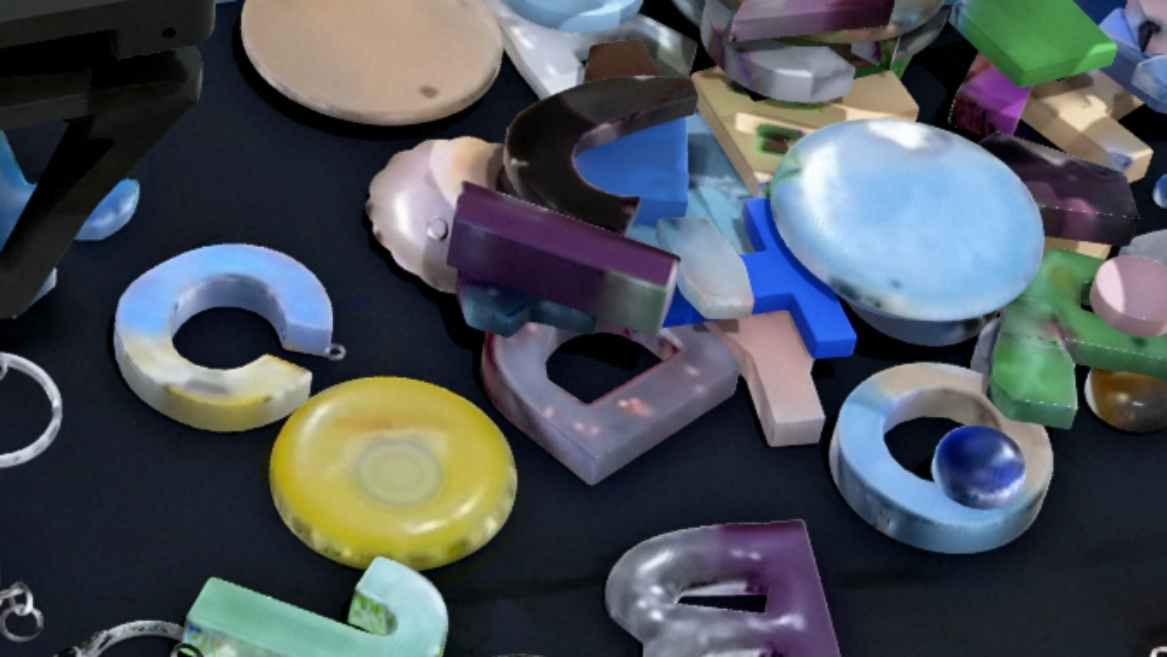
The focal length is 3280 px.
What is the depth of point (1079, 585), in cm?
64.7
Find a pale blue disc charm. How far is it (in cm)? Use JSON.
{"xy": [919, 257], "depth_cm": 67.7}
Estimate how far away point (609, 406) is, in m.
0.657
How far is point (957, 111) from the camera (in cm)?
72.4
